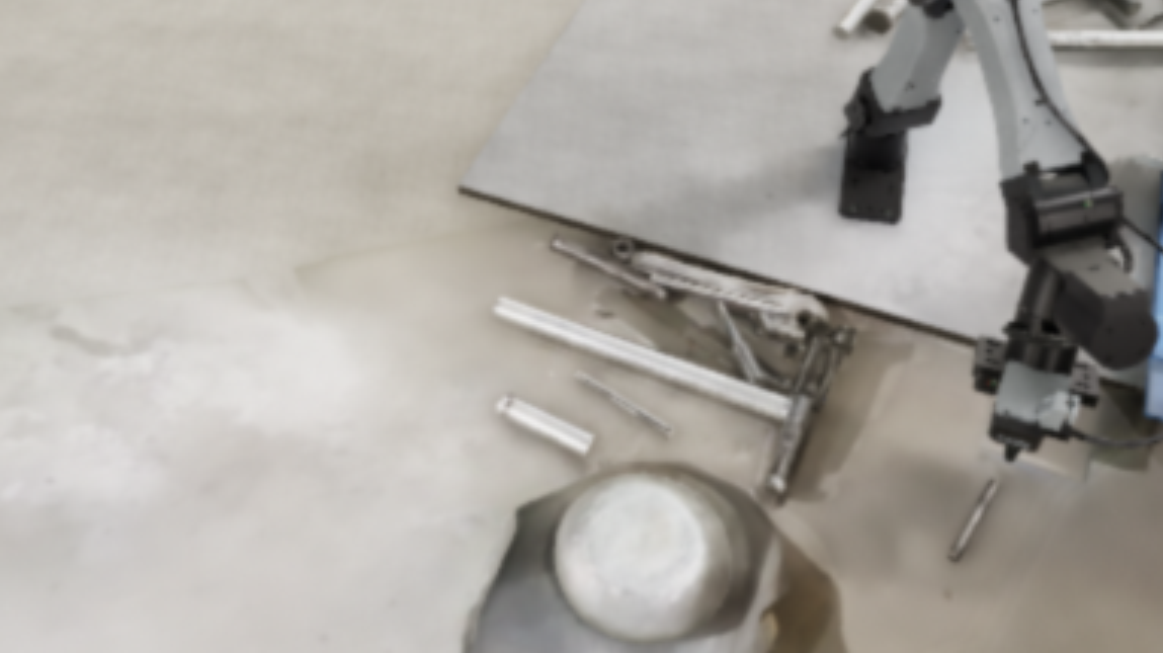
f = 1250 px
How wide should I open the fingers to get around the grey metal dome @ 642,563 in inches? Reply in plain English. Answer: About 6.5 inches, judging by the image.
